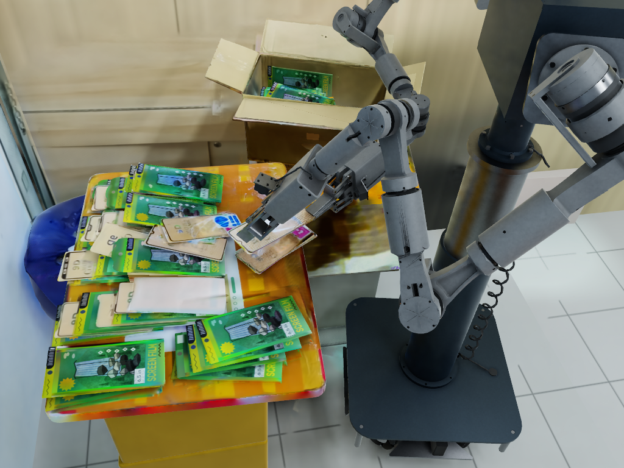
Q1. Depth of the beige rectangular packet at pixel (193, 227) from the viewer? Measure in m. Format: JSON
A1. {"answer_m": 1.19}

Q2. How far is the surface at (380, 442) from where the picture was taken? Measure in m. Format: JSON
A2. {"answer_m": 1.93}

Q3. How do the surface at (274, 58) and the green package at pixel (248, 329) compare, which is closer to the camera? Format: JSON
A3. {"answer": "green package at pixel (248, 329)"}

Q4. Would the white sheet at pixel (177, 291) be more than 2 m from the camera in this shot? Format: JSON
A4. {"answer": false}

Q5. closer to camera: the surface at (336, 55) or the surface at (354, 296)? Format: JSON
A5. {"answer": "surface at (336, 55)"}

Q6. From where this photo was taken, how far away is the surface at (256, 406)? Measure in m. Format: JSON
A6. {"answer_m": 1.15}

